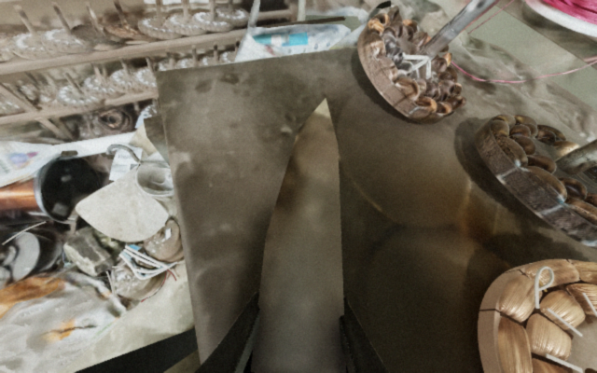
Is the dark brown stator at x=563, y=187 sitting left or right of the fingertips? right
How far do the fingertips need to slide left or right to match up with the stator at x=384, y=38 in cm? 8.0 centimetres to the right
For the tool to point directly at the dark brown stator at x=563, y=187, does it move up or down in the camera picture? up
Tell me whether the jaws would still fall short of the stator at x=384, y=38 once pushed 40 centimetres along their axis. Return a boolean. false
